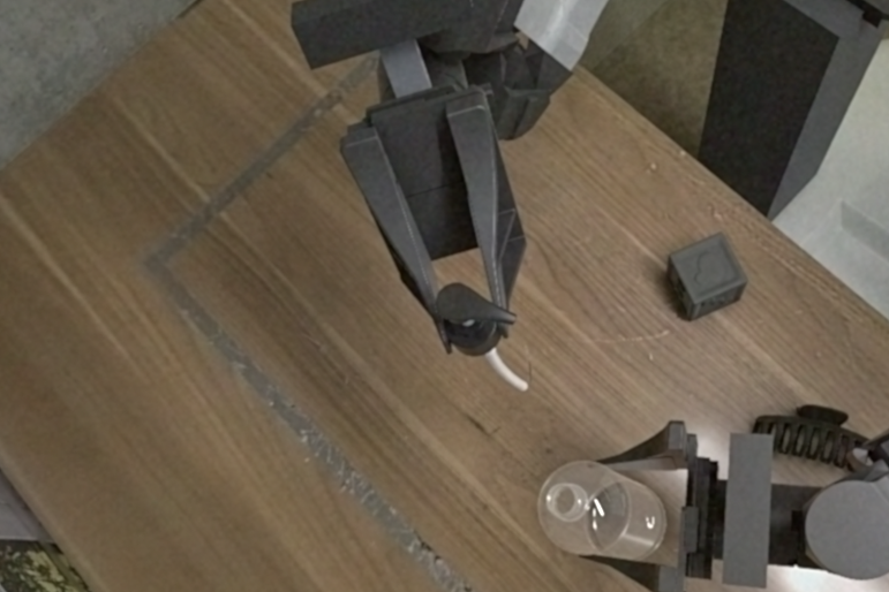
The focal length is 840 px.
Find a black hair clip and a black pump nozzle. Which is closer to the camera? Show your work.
Black hair clip: at (830, 419), depth ≈ 74.6 cm
Black pump nozzle: at (466, 313), depth ≈ 41.5 cm
Depths: 41.5 < 74.6
Answer: black pump nozzle
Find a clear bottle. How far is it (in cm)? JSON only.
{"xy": [585, 506], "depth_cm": 60.6}
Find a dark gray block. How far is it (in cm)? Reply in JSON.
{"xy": [700, 272], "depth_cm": 76.8}
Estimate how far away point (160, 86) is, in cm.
95.5
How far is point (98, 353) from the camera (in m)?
0.882
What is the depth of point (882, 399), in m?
0.773
